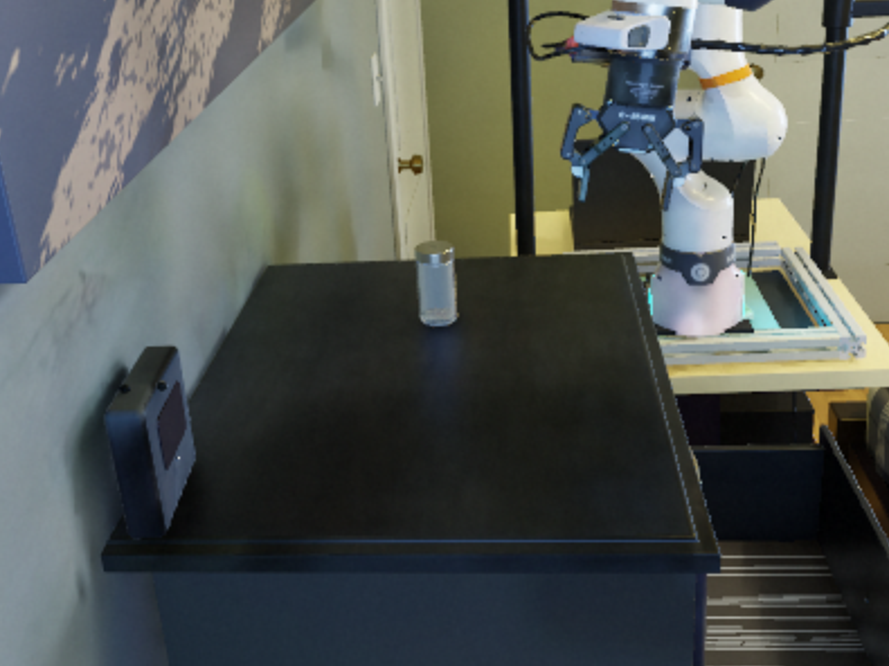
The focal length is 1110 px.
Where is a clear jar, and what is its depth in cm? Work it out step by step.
Location: (433, 309)
Edges: (434, 265), (439, 325)
Span in the image = sqrt((439 - 434)**2 + (325 - 265)**2) = 60 px
Real span ~ 7.2 cm
Depth = focal length * real span / span in the image = 1110 * 7.2 / 60 = 133.2 cm
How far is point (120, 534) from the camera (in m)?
0.93
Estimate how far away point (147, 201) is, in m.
1.06
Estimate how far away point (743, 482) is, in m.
1.50
